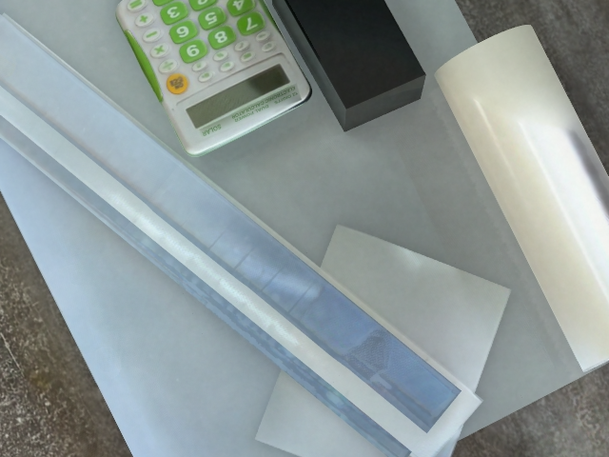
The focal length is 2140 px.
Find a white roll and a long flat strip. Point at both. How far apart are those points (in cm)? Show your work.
White roll: pixel (548, 220), depth ~ 160.1 cm
Long flat strip: pixel (92, 174), depth ~ 167.9 cm
Difference across the image ~ 35.0 cm
Depth difference = 167.9 - 160.1 = 7.8 cm
Total distance = sqrt(difference across the image**2 + depth difference**2) = sqrt(35.0**2 + 7.8**2) = 35.9 cm
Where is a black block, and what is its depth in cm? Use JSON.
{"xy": [359, 70], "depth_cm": 160.4}
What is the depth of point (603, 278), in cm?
159.0
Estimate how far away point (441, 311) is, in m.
1.666
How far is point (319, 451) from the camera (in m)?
1.650
